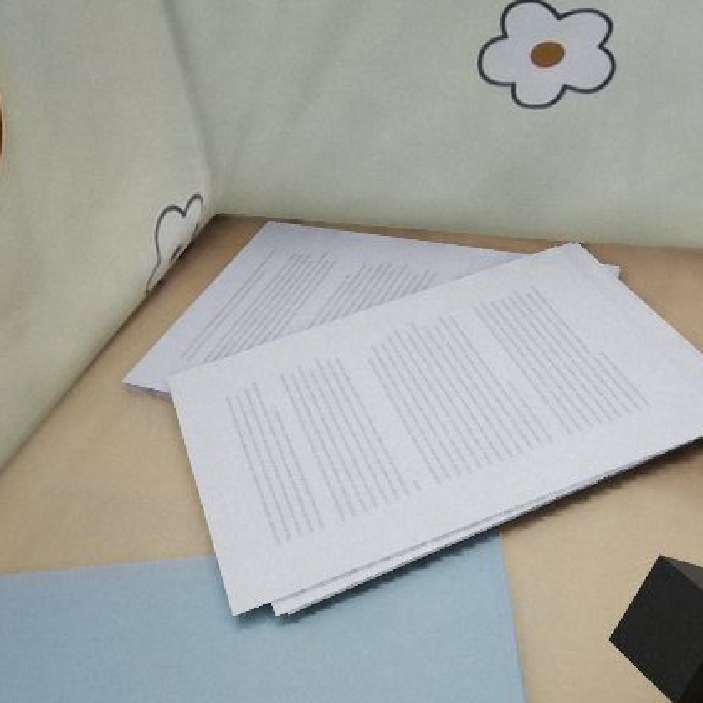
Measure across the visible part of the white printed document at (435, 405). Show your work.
Real span ≈ 29.7 cm
Endpoints: (199, 497), (637, 328)
Apparent span = √((637 - 199)² + (497 - 328)²) = 469 px
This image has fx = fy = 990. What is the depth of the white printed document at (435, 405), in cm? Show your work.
Depth = focal length · real span / apparent span = 990 · 29.7 / 469 = 62.7 cm
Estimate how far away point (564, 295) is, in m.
0.680
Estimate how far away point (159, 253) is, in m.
0.781
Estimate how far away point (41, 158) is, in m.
0.636
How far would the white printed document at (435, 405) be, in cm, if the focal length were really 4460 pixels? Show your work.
Depth = focal length · real span / apparent span = 4460 · 29.7 / 469 = 282.4 cm
